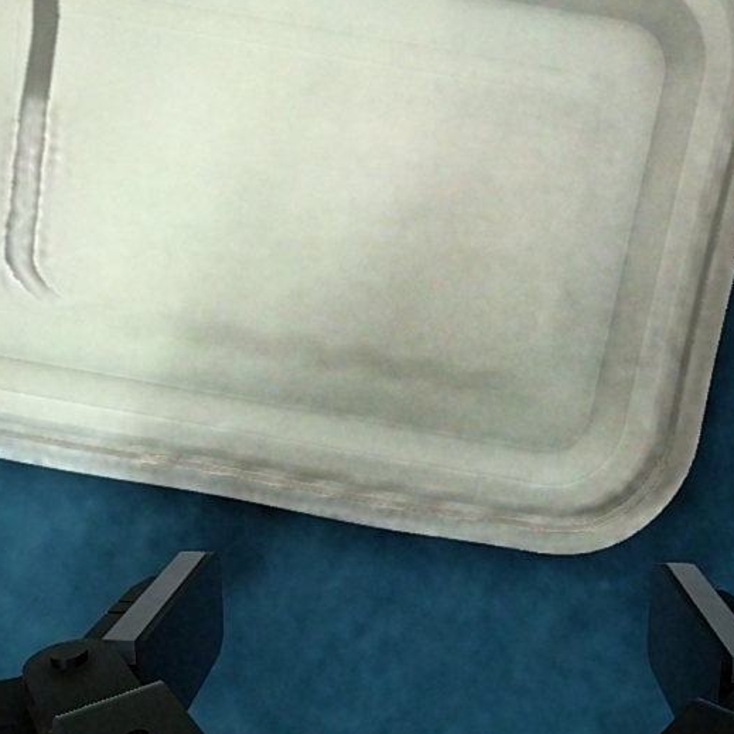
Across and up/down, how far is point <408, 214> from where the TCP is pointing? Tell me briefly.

Shift 0.2 inches to the left and 3.0 inches up.

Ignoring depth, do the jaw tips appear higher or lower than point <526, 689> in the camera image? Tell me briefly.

In the camera image, the jaw tips appear higher than point <526, 689>.

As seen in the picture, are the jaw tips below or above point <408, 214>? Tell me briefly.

The jaw tips appear below point <408, 214> in the picture.

